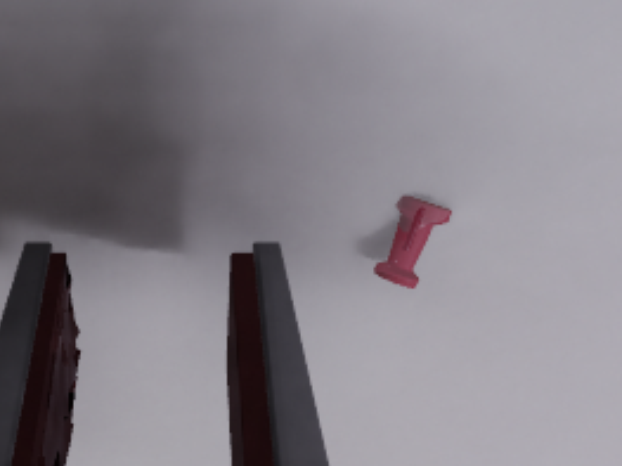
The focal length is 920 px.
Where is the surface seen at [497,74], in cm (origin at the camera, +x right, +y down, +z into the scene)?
(2.5, -2.2, 12.9)

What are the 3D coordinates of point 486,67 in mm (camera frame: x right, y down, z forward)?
(23, -23, 128)

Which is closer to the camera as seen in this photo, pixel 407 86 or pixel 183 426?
pixel 407 86

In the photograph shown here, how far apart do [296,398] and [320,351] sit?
68 mm

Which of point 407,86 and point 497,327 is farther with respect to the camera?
point 497,327

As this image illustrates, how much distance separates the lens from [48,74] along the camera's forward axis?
12.0 centimetres

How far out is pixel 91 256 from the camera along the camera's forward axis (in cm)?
14.6

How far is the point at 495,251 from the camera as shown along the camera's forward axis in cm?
15.4

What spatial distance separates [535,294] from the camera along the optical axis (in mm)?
163

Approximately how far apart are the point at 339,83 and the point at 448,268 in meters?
0.043

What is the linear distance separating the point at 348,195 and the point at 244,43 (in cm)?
3.2

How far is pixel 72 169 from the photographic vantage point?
0.132 meters

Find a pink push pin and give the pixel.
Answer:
(415, 240)

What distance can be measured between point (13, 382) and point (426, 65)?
68mm

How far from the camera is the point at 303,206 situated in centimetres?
14.3

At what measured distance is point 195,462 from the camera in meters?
0.190

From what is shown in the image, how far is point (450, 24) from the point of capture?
4.83 inches
